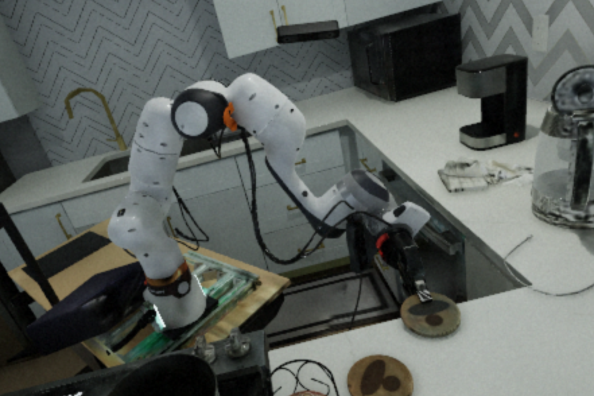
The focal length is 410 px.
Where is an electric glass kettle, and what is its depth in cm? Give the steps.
Location: (581, 165)
Edge pixels: (574, 220), (591, 64)
Apparent size = √((591 - 574)² + (220 - 64)²) = 157 px
True size ≈ 30.4 cm
Distance from the camera = focal length × true size / apparent size = 410 × 30.4 / 157 = 79.4 cm
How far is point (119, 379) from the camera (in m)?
0.801
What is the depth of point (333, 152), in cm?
203.7
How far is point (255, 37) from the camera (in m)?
2.069
